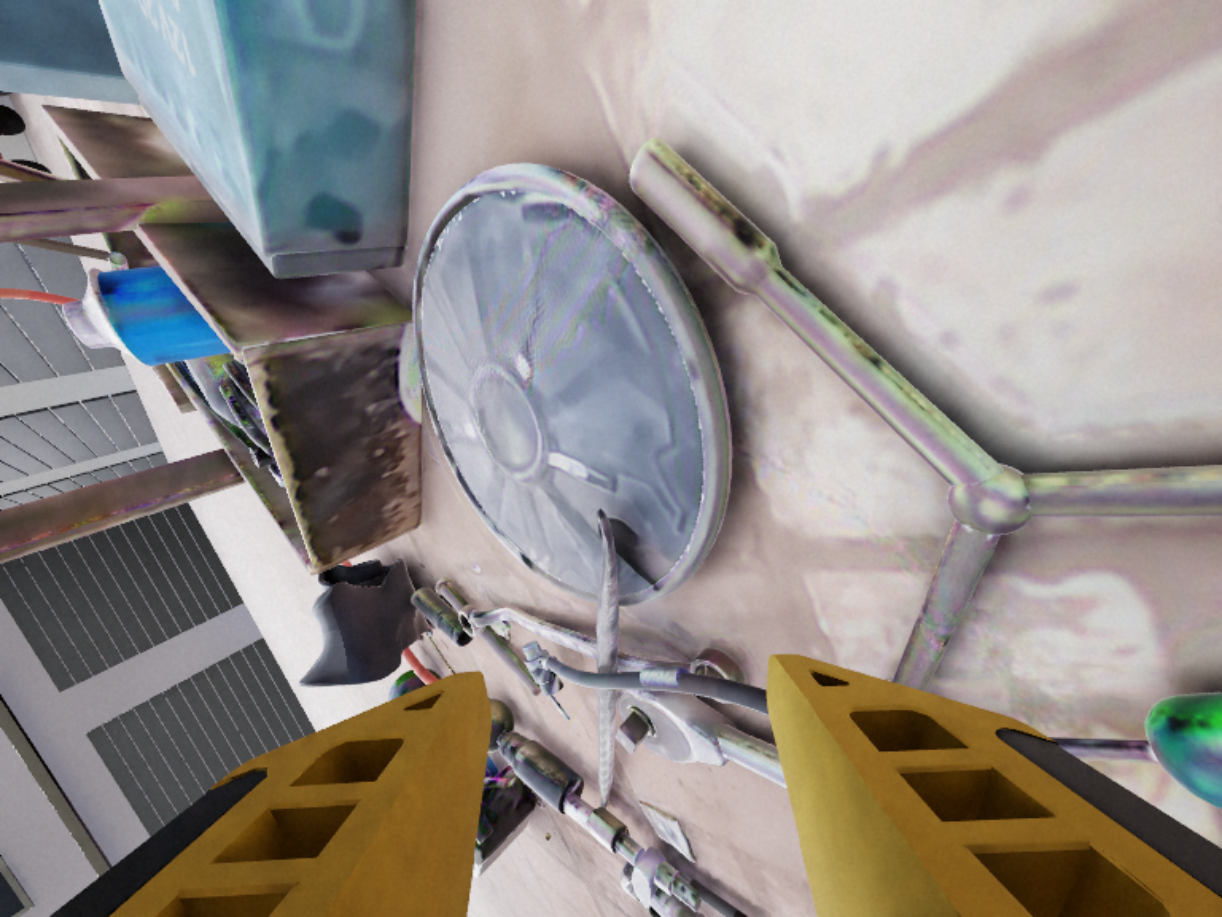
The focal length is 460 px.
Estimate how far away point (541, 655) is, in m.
0.320
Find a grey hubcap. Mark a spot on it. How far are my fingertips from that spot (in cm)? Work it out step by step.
Where the fingertips would meet: pixel (626, 678), depth ≈ 8.9 cm
Grey hubcap: pixel (576, 400), depth ≈ 18.0 cm
Forward = object depth − fingertip depth = 18.0 − 8.9 = 9.1 cm
Right of the fingertips ≈ -1.6 cm
Down from the fingertips ≈ -6.5 cm
Distance = √(forward² + right² + down²) = √(9.1² + (-1.6)² + (-6.5)²) = 11.3 cm
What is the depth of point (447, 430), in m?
0.278
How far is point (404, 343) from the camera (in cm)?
29.3
